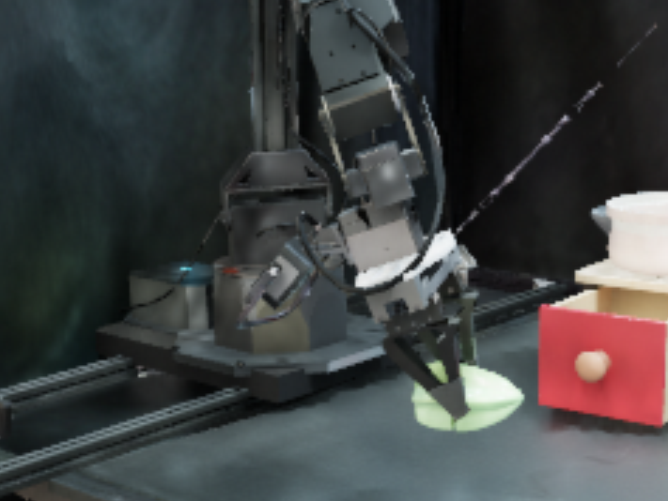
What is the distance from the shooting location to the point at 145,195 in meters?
1.494

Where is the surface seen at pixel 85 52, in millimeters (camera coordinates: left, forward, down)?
(254, 1485, -203)

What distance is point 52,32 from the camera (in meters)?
1.384

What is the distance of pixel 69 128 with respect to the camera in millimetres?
1392

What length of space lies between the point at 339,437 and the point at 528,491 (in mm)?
194

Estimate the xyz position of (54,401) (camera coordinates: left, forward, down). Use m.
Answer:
(0.264, 1.350, 0.142)

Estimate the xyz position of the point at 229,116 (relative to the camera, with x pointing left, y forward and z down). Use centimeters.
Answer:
(11.2, 156.1, -14.3)

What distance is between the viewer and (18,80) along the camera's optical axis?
1312 millimetres

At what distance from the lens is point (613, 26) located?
1.618m

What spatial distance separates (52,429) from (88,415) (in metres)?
0.047

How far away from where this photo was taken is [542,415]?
1275mm

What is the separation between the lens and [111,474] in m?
1.146

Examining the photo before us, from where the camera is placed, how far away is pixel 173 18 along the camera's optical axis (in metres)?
1.555

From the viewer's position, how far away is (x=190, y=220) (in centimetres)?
153.9

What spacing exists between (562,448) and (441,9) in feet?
2.291
